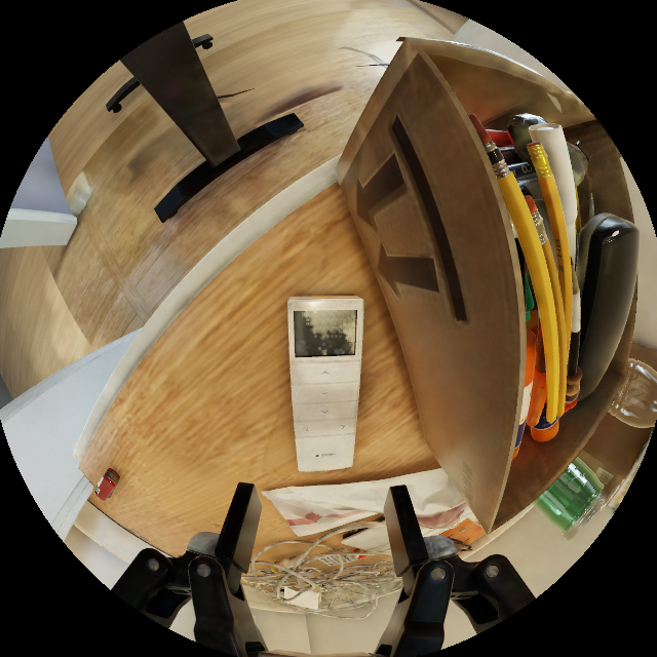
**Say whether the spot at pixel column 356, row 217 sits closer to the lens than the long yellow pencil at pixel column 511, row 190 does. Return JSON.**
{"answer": false}

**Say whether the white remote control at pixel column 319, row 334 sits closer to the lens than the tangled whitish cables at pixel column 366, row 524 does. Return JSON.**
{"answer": true}

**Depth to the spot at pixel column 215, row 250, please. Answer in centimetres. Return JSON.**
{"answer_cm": 12.7}

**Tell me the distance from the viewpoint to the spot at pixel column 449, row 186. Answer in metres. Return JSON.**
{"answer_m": 0.041}

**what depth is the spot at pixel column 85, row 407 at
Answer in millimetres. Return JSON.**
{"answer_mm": 218}

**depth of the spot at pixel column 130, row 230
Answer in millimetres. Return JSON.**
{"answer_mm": 682}

